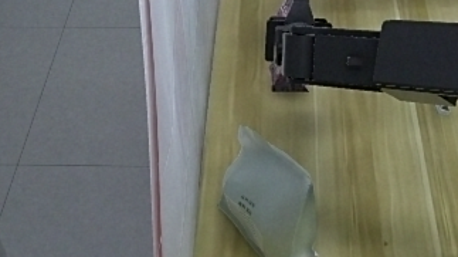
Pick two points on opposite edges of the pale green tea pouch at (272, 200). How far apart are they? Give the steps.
True span ≈ 18.3 cm
Opposite edges: (236, 157), (319, 256)
Span in the image = √((319 - 236)² + (256 - 157)²) = 129 px
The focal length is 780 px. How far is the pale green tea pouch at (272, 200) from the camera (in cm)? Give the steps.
Distance from the camera = focal length × true span / span in the image = 780 × 18.3 / 129 = 110.7 cm
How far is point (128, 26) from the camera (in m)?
2.663
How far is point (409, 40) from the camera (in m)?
0.928
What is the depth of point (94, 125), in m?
2.316
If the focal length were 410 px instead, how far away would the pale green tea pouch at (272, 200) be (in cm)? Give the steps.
Distance from the camera = focal length × true span / span in the image = 410 × 18.3 / 129 = 58.2 cm
